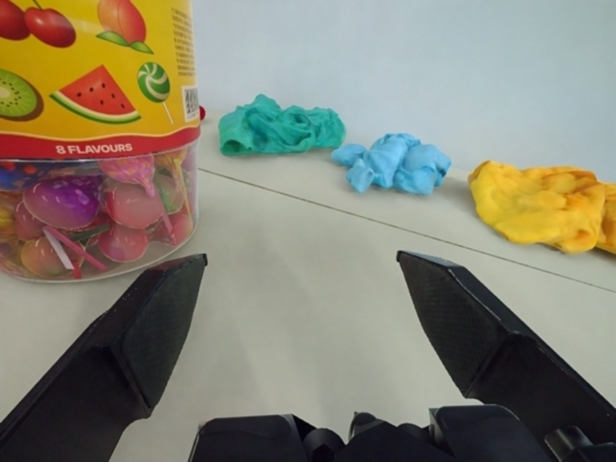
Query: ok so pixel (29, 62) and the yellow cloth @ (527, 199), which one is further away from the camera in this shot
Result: yellow cloth @ (527, 199)
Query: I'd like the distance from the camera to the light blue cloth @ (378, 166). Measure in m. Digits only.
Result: 0.374
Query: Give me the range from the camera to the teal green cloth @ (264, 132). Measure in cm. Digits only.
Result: 41.7
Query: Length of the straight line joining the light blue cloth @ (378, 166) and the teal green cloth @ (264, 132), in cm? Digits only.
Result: 20.6
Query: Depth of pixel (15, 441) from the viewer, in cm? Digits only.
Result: 3.6
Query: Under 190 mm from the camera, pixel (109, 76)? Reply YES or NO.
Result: YES
